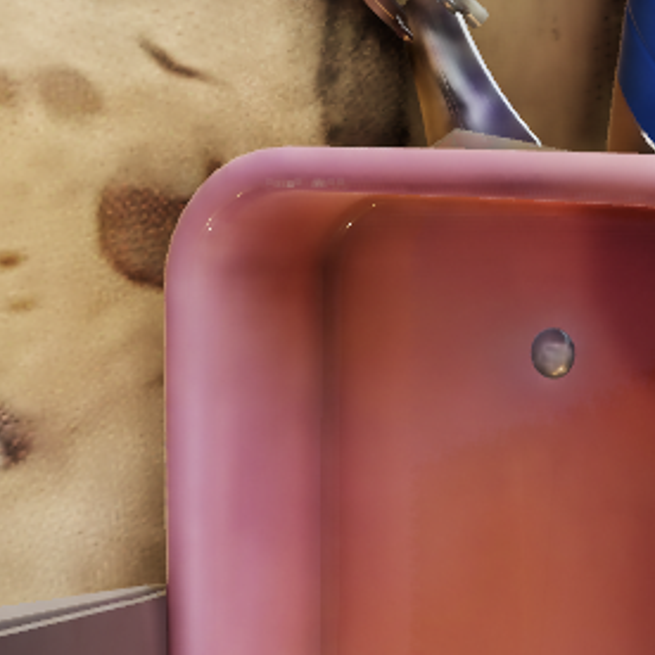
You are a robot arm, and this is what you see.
The depth of the spot at pixel [651, 468] is 105mm.
From the lens, the red wagon seen at [513, 594] is about 114mm away.
The straight-line distance between the red wagon seen at [513, 594] and the spot at pixel [195, 442] is 28mm.
The spot at pixel [195, 442] is at a depth of 109mm.
From the lens, the spot at pixel [34, 143] is about 115mm away.
From the viewpoint of this photo, the spot at pixel [388, 447] is 119mm away.
The estimated depth of the spot at pixel [198, 383] from the camera is 108mm.
Along the camera's viewing axis, the spot at pixel [418, 297] is 116mm out.
